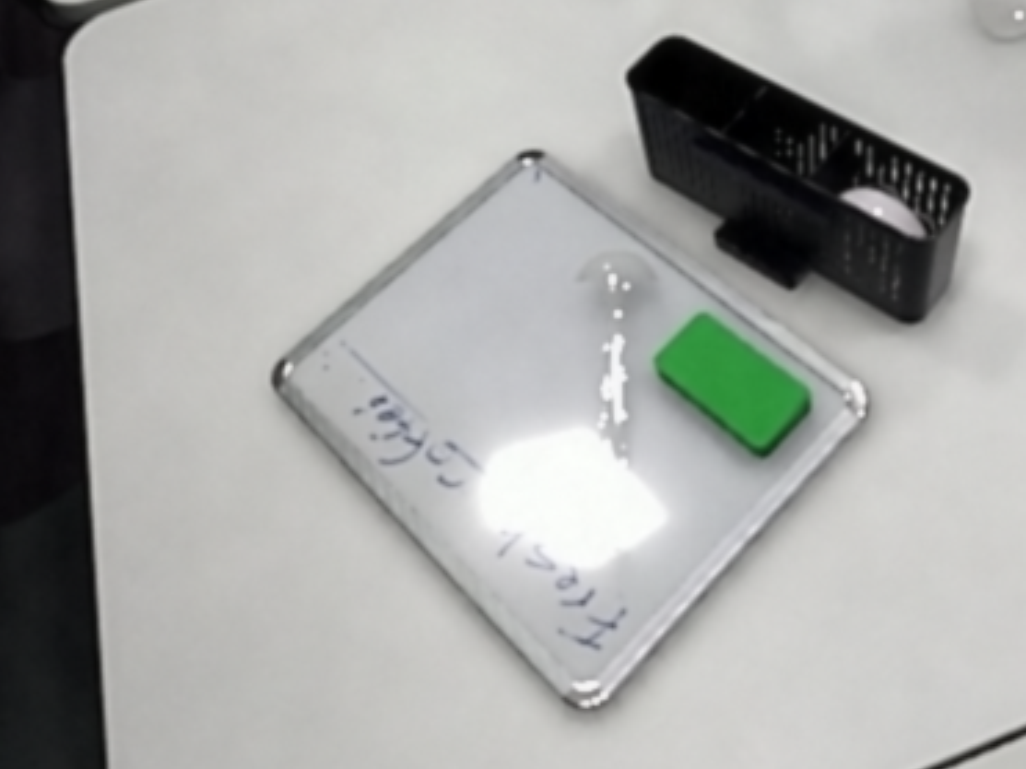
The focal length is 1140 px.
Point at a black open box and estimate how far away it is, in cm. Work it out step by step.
Location: (692, 142)
Edges: (633, 112), (953, 272)
Size in the image = √((953 - 633)² + (272 - 112)²) = 358 px
True size ≈ 26.1 cm
Distance = focal length · true size / size in the image = 1140 · 26.1 / 358 = 83.1 cm
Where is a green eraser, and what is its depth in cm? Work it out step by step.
Location: (731, 391)
Edges: (676, 335), (793, 431)
Size in the image = √((793 - 676)² + (431 - 335)²) = 151 px
True size ≈ 10.5 cm
Distance = focal length · true size / size in the image = 1140 · 10.5 / 151 = 79.3 cm
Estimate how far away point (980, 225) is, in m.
0.856
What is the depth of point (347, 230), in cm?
94.6
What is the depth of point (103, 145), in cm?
104.6
